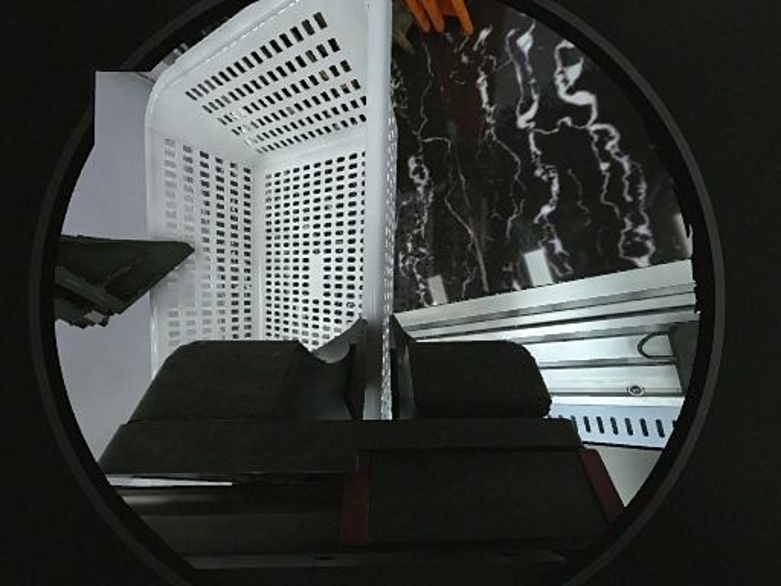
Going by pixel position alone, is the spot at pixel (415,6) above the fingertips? yes
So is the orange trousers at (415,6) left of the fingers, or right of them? right
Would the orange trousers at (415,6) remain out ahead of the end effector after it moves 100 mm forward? yes
